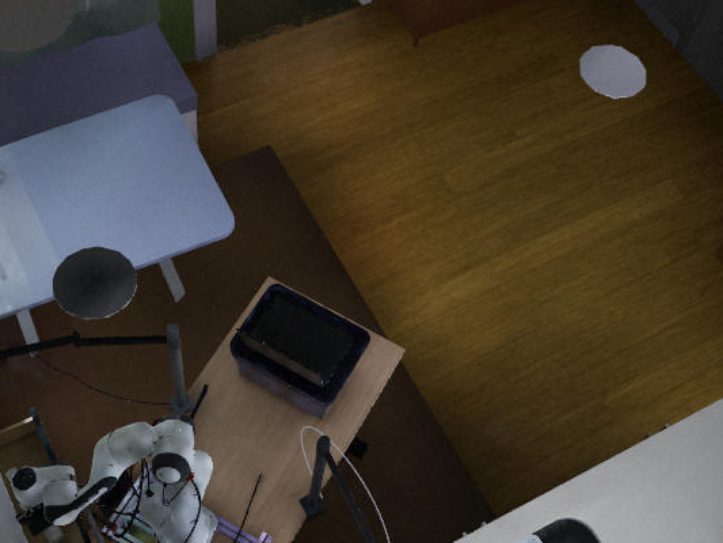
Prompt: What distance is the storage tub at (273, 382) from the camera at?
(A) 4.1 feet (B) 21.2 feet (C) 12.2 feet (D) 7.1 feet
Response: C

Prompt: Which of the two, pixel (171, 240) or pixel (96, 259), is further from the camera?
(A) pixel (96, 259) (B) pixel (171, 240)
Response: B

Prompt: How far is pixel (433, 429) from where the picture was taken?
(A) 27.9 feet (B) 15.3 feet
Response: B

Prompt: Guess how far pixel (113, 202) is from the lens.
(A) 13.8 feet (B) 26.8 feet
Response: A

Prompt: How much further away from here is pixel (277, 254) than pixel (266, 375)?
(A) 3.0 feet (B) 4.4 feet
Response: B

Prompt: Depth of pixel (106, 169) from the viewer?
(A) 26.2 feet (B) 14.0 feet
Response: B

